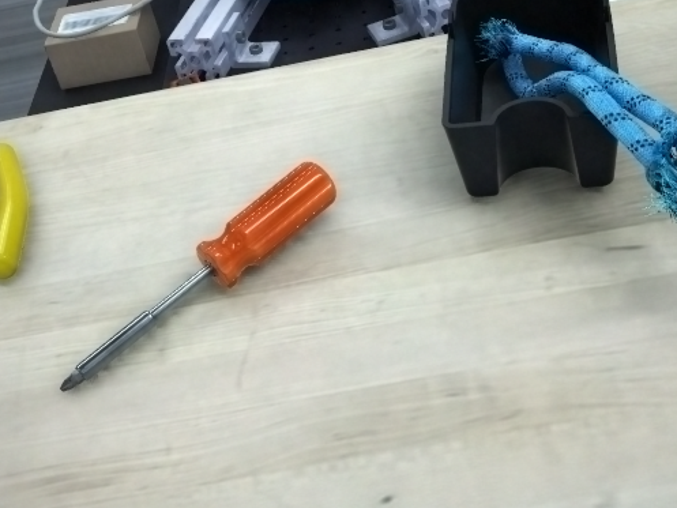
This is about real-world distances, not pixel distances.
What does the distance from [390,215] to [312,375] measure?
12.6 cm

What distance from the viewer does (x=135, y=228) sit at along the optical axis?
28.77 inches

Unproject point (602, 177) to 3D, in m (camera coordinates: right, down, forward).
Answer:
(0.147, -0.042, 0.663)

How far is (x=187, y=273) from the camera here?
688mm

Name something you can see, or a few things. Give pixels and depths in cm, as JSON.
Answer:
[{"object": "yellow wrench", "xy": [0, 263], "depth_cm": 70.7}, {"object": "orange screwdriver", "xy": [271, 218], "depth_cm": 66.5}, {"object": "small carton", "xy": [128, 38], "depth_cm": 111.3}, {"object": "blue rope", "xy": [632, 136], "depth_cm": 58.6}]

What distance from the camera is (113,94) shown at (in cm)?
112.5

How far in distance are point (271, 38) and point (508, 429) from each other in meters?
0.647

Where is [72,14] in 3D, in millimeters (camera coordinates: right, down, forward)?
(-259, -234, 1156)

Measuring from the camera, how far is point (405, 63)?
811 mm

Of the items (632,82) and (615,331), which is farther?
(632,82)

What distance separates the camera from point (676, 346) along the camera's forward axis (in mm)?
574

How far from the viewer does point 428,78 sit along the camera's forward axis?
79.2 cm

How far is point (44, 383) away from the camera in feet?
2.107

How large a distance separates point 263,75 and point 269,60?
248mm

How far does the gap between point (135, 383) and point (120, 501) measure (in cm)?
7.7

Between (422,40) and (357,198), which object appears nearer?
(357,198)

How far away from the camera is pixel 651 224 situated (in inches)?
25.25

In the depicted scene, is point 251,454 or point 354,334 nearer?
point 251,454
